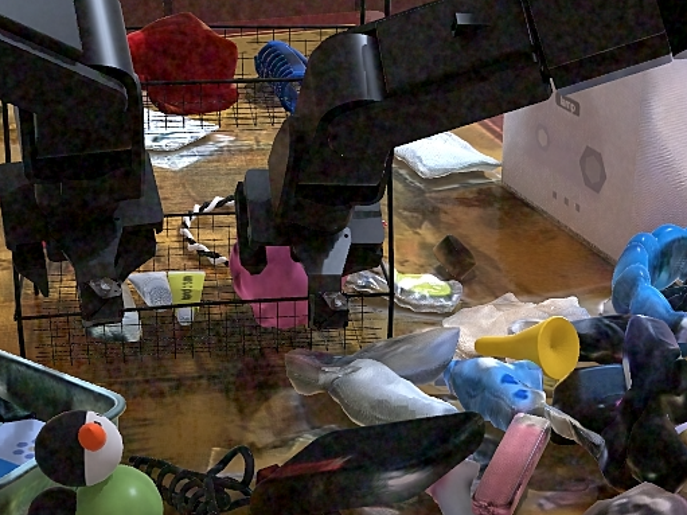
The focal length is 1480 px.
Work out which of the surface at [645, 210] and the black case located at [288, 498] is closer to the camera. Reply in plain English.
The black case located at [288, 498] is closer to the camera.
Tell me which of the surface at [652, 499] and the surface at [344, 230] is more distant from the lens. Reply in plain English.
The surface at [344, 230].
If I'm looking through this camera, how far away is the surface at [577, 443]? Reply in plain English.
1.046 m from the camera.
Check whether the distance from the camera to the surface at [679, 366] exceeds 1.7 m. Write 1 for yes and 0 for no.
0
